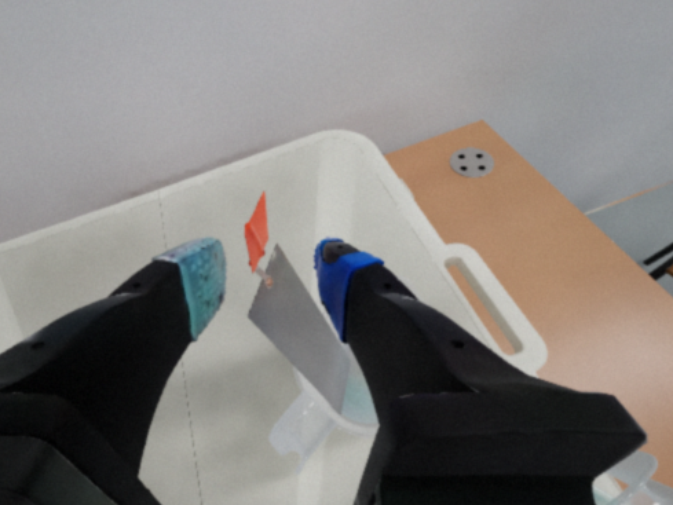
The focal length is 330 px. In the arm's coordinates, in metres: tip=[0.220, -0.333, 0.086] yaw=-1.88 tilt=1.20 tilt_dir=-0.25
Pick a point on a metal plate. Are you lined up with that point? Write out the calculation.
Metal plate: pixel (277, 308)
Spot straight below the gripper: (298, 315)
Offset right in the image: about -0.008 m
Offset up in the image: about -0.005 m, after correcting for the viewing angle (in raw pixels, the point is above the landing spot)
Image right, in the arm's axes = (cos(yaw), sin(yaw)) = (cos(-1.88), sin(-1.88)) = (-0.304, -0.953)
Image up, in the arm's axes = (-sin(yaw), cos(yaw)) = (0.953, -0.304)
Move = offset right * image right + offset up * image up = -0.008 * (-0.304, -0.953) + (-0.005) * (0.953, -0.304) = (-0.002, 0.009) m
New position = tip + move = (0.220, -0.333) + (-0.002, 0.009) = (0.218, -0.324) m
Length of the move = sqrt((-0.002)^2 + 0.009^2) = 0.009 m
Lined up (within 0.02 m)? 0.009 < 0.02, so yes
